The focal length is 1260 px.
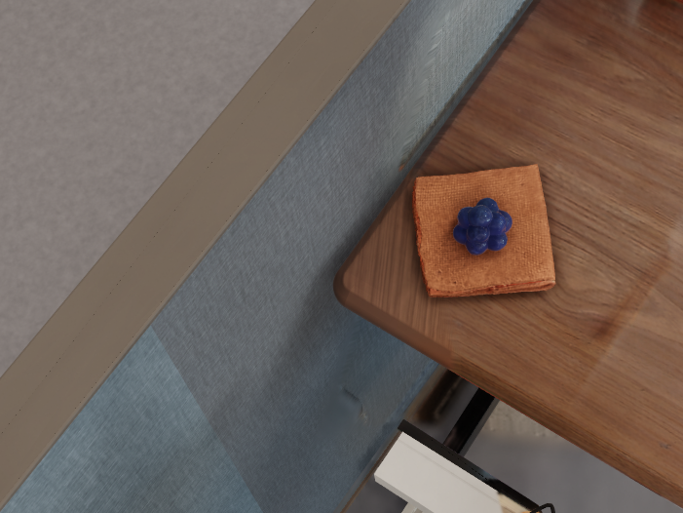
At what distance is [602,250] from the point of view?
1.026 metres

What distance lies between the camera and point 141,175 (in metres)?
1.822

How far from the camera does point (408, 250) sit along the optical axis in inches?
40.95

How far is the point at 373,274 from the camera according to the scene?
3.391 feet

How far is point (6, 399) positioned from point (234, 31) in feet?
3.991

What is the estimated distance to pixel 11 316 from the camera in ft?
5.722

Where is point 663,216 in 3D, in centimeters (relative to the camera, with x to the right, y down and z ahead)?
(26.2, -3.3, 103.4)

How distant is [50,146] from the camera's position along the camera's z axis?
1.856 meters

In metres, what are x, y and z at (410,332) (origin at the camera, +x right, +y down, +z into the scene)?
(0.056, 0.061, 1.013)

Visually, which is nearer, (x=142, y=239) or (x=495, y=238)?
(x=142, y=239)

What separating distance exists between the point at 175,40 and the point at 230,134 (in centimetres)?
111.5

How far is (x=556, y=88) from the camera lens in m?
1.093

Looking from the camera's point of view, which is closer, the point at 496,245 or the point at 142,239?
the point at 142,239

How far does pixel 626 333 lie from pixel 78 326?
0.439 meters

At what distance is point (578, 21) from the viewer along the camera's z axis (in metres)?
1.119

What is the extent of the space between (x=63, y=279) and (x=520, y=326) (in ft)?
3.041

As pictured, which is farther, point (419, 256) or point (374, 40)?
point (419, 256)
